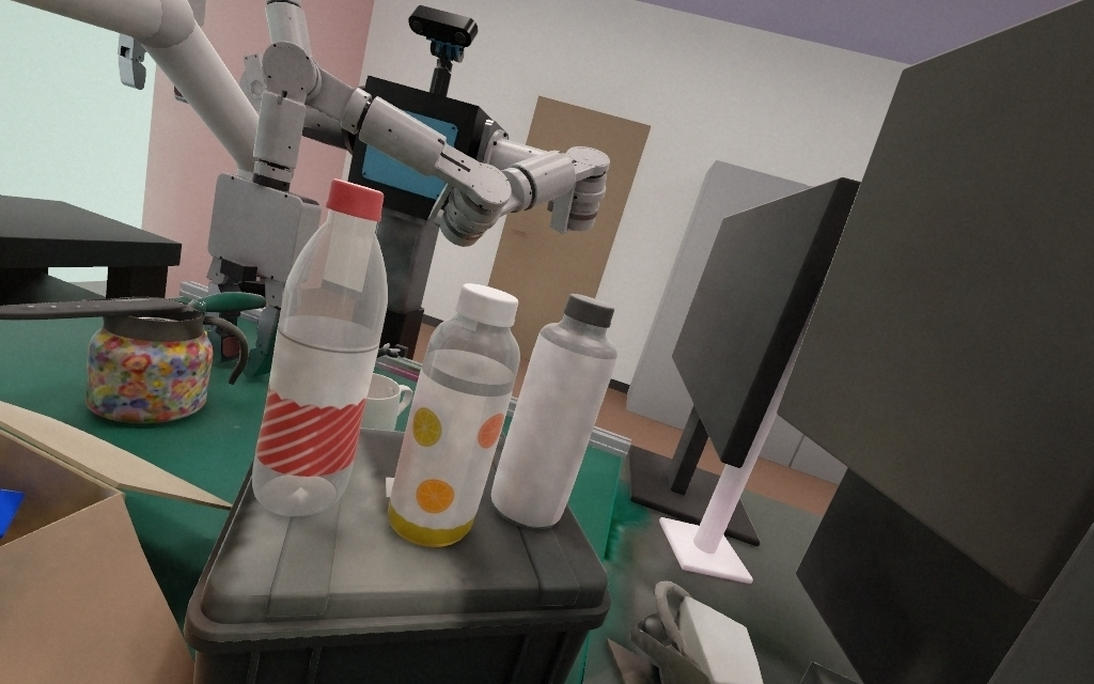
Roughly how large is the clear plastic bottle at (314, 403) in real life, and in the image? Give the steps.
Real size ≈ 19.9 cm
Endpoints: (292, 516), (352, 216)
Apparent size = sqrt((352 - 292)^2 + (516 - 216)^2) = 306 px
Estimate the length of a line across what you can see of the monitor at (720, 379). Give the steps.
Real size ≈ 48.9 cm
Endpoints: (665, 513), (797, 192)
Apparent size = sqrt((797 - 665)^2 + (513 - 192)^2) = 347 px
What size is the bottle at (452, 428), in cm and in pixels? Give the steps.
Real size ≈ 16.0 cm
Endpoints: (421, 544), (482, 322)
Apparent size = sqrt((482 - 421)^2 + (544 - 322)^2) = 230 px
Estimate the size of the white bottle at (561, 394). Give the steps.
Real size ≈ 17.1 cm
Endpoints: (519, 526), (585, 322)
Apparent size = sqrt((585 - 519)^2 + (526 - 322)^2) = 214 px
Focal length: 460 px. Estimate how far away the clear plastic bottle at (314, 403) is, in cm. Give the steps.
Depth = focal length * real size / apparent size = 460 * 19.9 / 306 = 29.9 cm
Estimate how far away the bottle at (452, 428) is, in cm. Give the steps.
Depth = focal length * real size / apparent size = 460 * 16.0 / 230 = 32.0 cm
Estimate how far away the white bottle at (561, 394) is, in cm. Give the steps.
Depth = focal length * real size / apparent size = 460 * 17.1 / 214 = 36.8 cm
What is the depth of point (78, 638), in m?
0.25
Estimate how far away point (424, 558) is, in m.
0.32
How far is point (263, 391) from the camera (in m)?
0.71
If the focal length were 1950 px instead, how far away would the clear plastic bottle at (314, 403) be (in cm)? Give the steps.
Depth = focal length * real size / apparent size = 1950 * 19.9 / 306 = 126.8 cm
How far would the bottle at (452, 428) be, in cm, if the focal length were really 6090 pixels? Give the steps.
Depth = focal length * real size / apparent size = 6090 * 16.0 / 230 = 423.7 cm
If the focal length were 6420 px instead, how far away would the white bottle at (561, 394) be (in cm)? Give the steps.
Depth = focal length * real size / apparent size = 6420 * 17.1 / 214 = 513.0 cm
